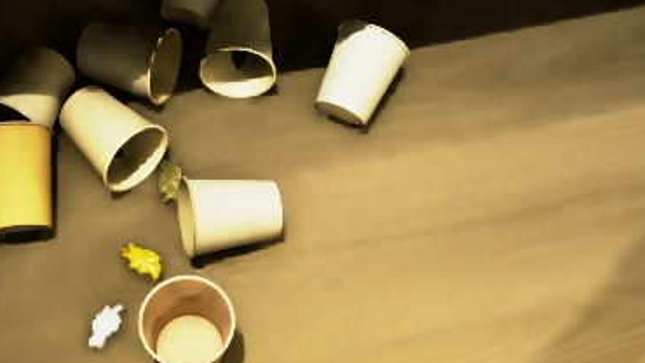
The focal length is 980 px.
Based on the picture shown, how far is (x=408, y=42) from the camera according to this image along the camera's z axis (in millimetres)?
1028

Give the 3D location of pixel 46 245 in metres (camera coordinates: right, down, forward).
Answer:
(-0.259, 0.060, 0.904)

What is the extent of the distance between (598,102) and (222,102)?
0.38 meters

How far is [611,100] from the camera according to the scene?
3.358ft

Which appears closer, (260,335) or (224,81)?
(260,335)

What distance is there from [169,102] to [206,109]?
0.123 ft

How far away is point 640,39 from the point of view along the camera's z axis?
3.464 feet

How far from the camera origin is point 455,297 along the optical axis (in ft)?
3.03

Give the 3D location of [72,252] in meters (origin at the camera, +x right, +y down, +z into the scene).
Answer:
(-0.234, 0.066, 0.904)

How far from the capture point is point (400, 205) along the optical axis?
3.135 ft

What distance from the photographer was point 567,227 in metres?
0.96

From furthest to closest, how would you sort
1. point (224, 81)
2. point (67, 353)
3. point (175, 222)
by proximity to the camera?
point (224, 81)
point (175, 222)
point (67, 353)

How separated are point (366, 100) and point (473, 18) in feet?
0.59

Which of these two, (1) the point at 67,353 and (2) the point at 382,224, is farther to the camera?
(2) the point at 382,224

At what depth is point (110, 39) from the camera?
3.058 feet

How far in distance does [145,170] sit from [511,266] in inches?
14.18

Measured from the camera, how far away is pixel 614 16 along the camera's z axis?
1.06m
